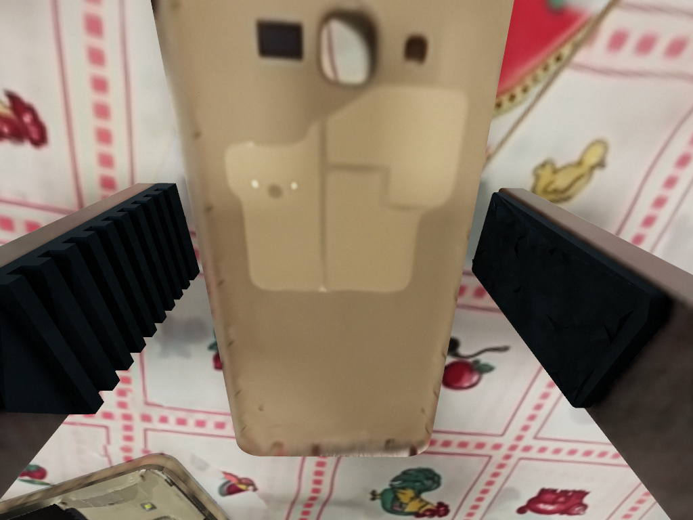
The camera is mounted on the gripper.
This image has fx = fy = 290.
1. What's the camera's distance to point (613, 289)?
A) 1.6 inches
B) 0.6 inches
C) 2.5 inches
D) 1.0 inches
A) 1.6 inches
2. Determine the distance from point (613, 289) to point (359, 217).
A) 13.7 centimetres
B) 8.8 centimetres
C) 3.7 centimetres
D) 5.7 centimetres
D) 5.7 centimetres
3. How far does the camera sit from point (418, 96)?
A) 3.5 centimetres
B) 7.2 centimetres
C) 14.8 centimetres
B) 7.2 centimetres
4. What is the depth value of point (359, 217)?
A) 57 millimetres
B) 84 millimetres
B) 84 millimetres
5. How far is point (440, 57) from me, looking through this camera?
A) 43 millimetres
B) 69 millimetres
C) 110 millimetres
B) 69 millimetres
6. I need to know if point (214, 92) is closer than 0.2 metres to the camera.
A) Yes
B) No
A) Yes
